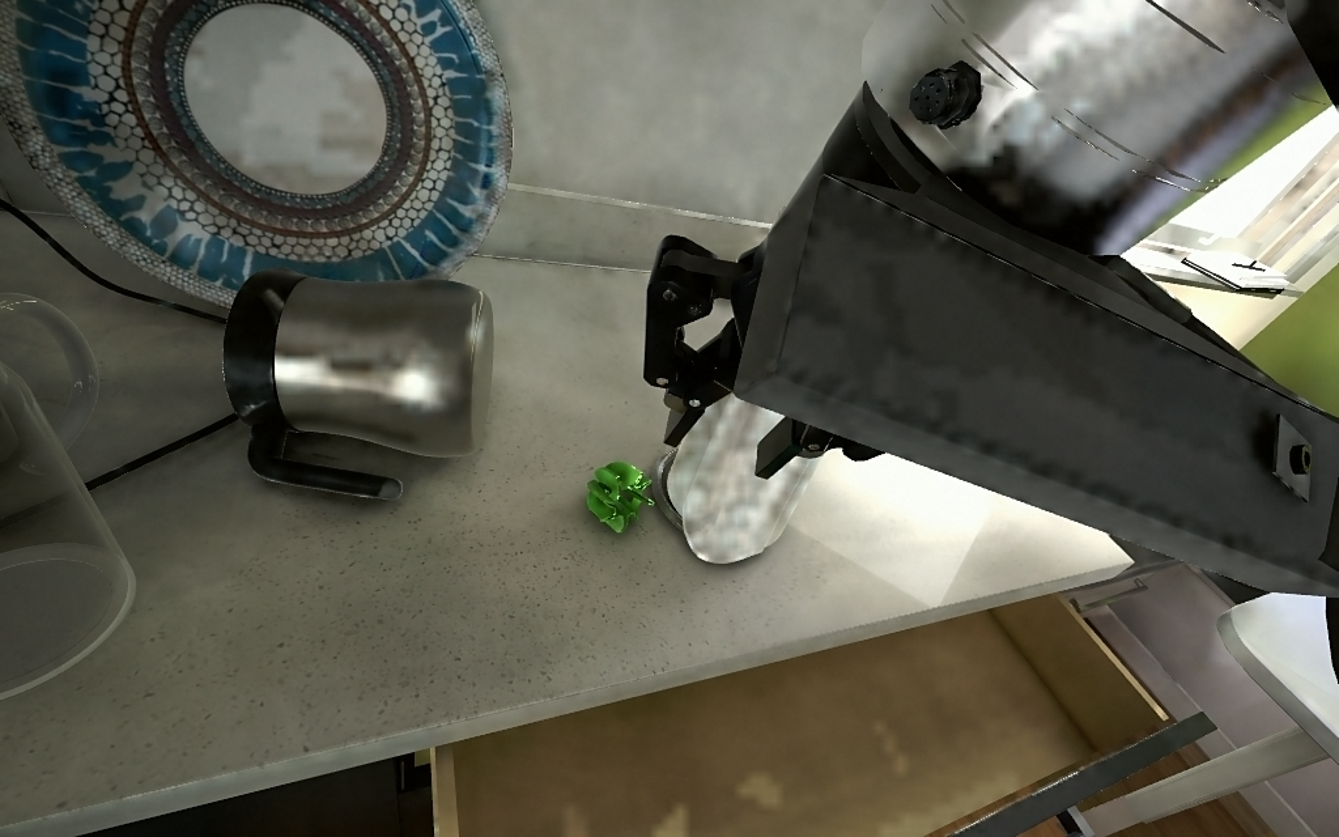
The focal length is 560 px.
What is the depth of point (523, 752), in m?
0.520
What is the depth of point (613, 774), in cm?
52.7
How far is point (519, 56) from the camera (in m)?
0.681
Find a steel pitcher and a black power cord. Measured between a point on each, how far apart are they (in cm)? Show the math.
Steel pitcher: at (387, 369), depth ≈ 42.3 cm
Black power cord: at (41, 234), depth ≈ 50.5 cm
Offset across the image ≈ 37.4 cm
Depth offset = 50.5 - 42.3 = 8.2 cm
Straight-line distance = sqrt(offset across the image^2 + depth offset^2) = sqrt(37.4^2 + 8.2^2) = 38.3 cm
